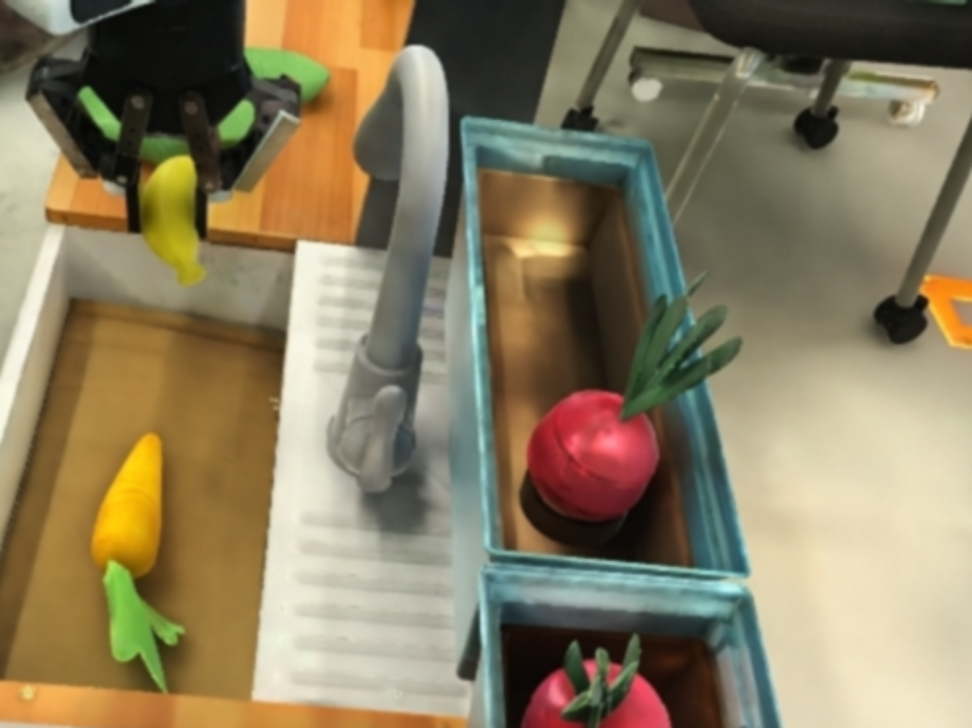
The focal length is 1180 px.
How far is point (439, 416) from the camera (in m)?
0.678
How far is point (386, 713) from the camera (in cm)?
55.1
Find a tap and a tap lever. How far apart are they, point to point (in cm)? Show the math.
Tap: pixel (400, 154), depth: about 60.1 cm
Tap lever: pixel (368, 439), depth: about 58.3 cm
Gap in the image plane: about 14.6 cm
Depth gap = 60.1 - 58.3 = 1.8 cm
Distance = sqrt(gap in the image plane^2 + depth gap^2) = sqrt(14.6^2 + 1.8^2) = 14.7 cm
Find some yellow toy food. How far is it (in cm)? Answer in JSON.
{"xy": [160, 235], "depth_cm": 64.8}
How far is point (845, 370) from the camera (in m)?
1.612
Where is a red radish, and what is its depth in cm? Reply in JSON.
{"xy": [583, 445], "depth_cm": 46.4}
